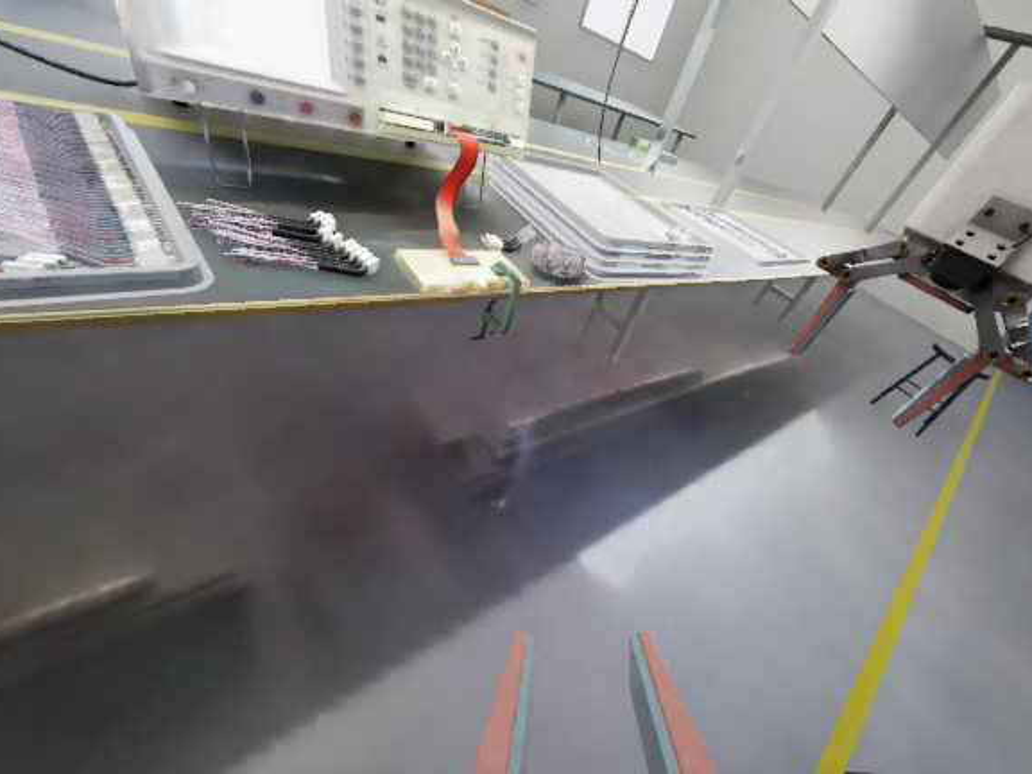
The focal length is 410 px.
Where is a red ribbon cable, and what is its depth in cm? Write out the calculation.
Location: (464, 171)
Edge pixels: (448, 256), (461, 132)
Size in pixels = √((461 - 448)² + (256 - 132)²) = 125 px
Real size ≈ 14.8 cm
Depth = focal length · real size / size in pixels = 410 · 14.8 / 125 = 48.5 cm
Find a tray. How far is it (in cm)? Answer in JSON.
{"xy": [593, 199], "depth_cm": 77.4}
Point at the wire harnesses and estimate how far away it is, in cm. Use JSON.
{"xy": [81, 176], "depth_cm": 38.1}
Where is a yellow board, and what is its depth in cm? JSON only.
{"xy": [421, 273], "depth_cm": 44.8}
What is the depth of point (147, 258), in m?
0.323
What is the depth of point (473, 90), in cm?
53.3
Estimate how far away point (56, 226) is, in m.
0.321
